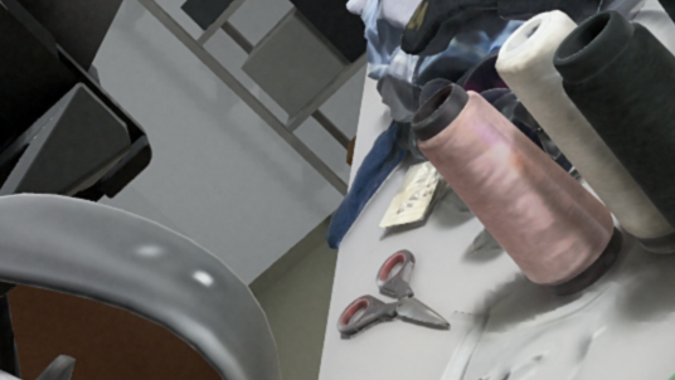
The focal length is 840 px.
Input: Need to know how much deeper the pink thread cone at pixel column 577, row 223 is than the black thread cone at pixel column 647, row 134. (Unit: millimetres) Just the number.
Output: 91
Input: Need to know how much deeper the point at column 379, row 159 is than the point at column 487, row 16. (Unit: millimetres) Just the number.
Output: 160
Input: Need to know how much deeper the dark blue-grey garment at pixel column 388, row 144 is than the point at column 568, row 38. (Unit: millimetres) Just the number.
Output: 487
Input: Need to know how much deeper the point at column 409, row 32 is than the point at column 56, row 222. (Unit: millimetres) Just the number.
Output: 563
